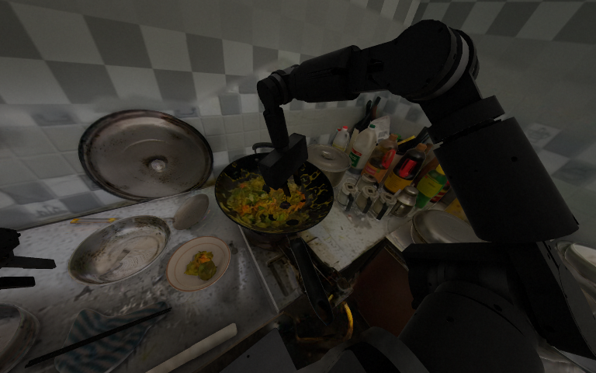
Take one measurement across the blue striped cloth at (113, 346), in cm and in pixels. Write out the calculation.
True size ≈ 6.5 cm
Edges: (109, 335), (120, 363)
Apparent size = √((120 - 109)² + (363 - 335)²) = 30 px
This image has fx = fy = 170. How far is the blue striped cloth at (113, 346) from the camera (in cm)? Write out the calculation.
Distance from the camera = focal length · true size / apparent size = 170 · 6.5 / 30 = 36.8 cm
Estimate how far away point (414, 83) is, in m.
0.187
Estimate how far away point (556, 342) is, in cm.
16.7
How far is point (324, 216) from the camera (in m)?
0.486
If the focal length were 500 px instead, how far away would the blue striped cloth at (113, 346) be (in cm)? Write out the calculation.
Distance from the camera = focal length · true size / apparent size = 500 · 6.5 / 30 = 108.3 cm
